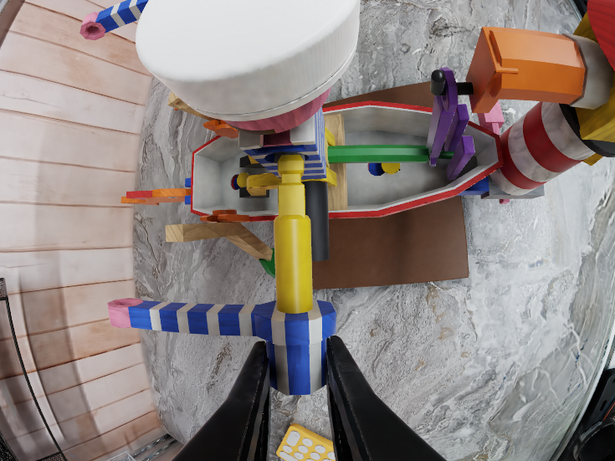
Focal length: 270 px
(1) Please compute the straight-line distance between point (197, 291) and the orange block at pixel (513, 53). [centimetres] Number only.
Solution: 38.9
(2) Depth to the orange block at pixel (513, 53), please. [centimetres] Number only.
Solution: 3.4
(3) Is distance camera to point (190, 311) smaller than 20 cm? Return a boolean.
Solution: true
